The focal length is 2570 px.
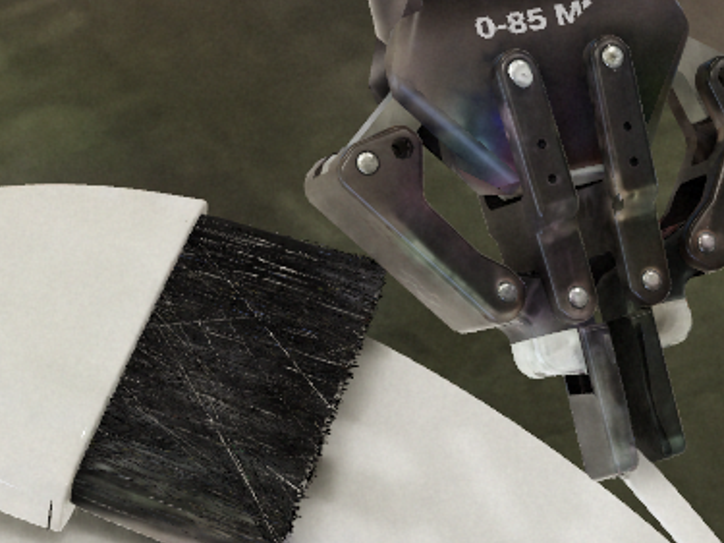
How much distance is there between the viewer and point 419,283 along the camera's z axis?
0.640m

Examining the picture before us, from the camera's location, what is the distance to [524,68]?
0.634 metres

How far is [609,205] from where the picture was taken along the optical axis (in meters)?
0.645

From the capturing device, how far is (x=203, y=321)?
2.610ft

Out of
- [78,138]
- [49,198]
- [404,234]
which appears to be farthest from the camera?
[78,138]

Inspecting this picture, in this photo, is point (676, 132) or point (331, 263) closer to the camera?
point (331, 263)

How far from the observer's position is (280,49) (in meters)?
2.299

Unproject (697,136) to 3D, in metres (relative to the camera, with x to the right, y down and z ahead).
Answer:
(0.088, -0.036, 0.674)

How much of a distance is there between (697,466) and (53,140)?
643 mm

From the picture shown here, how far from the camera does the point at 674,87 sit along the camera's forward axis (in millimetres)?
671

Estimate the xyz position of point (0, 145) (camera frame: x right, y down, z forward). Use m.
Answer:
(-0.303, -0.106, 2.175)

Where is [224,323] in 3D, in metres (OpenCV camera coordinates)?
(-0.042, 0.016, 0.798)

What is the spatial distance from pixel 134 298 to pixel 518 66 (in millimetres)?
201

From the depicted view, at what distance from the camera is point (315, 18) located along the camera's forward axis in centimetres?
234.1

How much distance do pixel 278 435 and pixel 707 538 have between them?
6.99 inches

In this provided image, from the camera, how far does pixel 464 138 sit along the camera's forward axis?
63.6 cm

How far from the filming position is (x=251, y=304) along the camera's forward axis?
0.806 m

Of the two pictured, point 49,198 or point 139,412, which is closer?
point 139,412

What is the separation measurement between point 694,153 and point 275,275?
18.9 centimetres

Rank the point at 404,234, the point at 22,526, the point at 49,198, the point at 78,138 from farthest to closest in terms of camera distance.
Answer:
1. the point at 78,138
2. the point at 49,198
3. the point at 22,526
4. the point at 404,234

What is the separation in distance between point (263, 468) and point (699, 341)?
127.2 cm

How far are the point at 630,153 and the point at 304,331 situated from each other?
7.45 inches

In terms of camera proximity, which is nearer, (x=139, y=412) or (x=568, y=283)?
(x=568, y=283)
